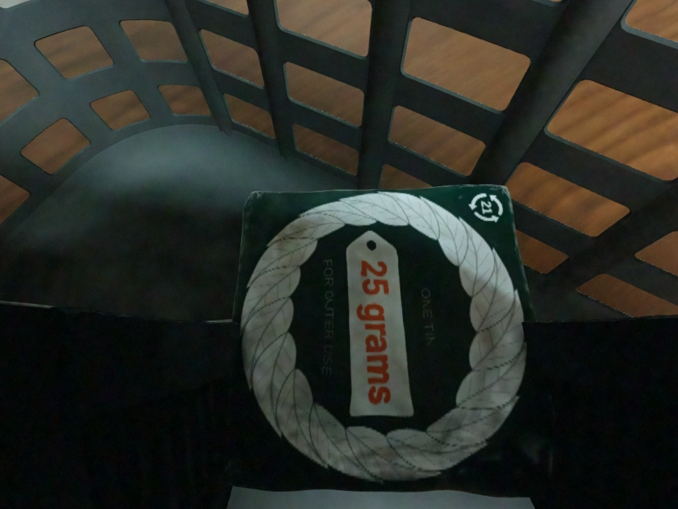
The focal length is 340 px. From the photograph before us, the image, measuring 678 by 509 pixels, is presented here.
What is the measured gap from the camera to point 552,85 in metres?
0.067

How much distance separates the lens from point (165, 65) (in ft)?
0.400

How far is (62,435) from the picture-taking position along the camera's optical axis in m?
0.028

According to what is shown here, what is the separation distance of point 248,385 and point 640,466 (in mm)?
60

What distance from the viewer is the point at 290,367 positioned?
6.6 centimetres

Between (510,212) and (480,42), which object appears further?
(480,42)

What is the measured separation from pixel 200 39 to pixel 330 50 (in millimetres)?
50

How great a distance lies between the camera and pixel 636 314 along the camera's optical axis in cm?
15.1

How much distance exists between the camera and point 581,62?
6.2cm

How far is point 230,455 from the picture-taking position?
0.203ft

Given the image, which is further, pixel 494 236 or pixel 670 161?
pixel 670 161

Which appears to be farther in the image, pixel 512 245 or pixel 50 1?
pixel 50 1

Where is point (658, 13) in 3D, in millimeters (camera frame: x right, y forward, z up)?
(206, 219, 155)

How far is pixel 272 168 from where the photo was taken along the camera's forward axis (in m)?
0.148

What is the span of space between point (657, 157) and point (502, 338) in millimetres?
190

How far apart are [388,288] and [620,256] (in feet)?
0.216

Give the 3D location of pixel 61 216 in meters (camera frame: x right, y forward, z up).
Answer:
(-0.115, 0.141, 0.016)
